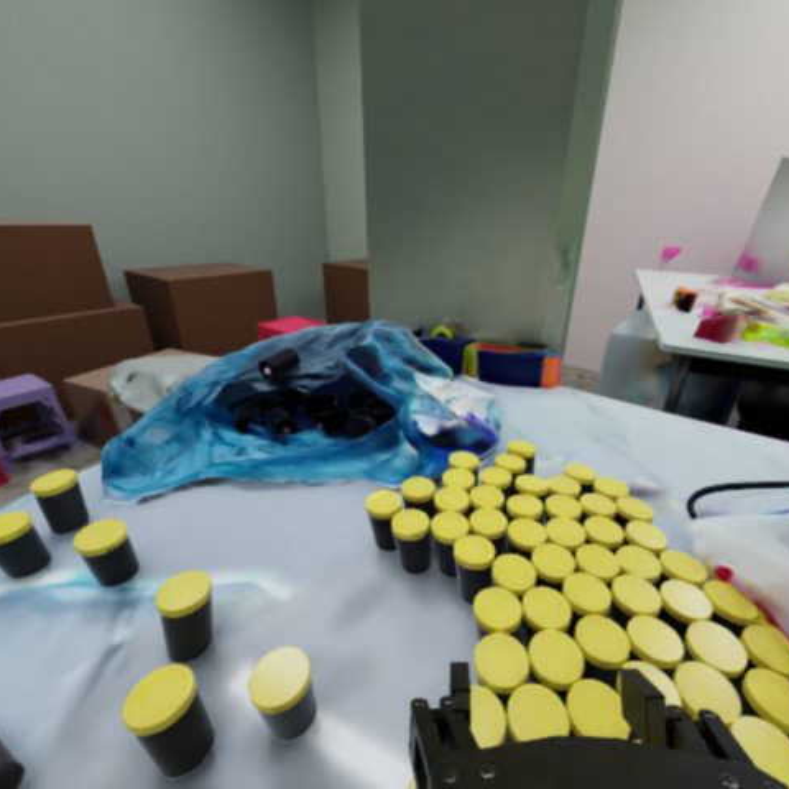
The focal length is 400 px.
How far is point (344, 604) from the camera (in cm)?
32.2
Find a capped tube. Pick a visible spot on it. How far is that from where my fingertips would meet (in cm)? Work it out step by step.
Where the fingertips would meet: at (545, 691), depth: about 16.1 cm
Capped tube: at (270, 686), depth: about 21.8 cm
Forward = object depth - fingertip depth = 21.8 - 16.1 = 5.7 cm
Right of the fingertips: about -13.4 cm
Down from the fingertips: about 3.8 cm
Total distance = sqrt(forward^2 + right^2 + down^2) = sqrt(5.7^2 + (-13.4)^2 + 3.8^2) = 15.0 cm
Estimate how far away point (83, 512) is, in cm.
38.2
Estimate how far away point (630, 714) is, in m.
0.155
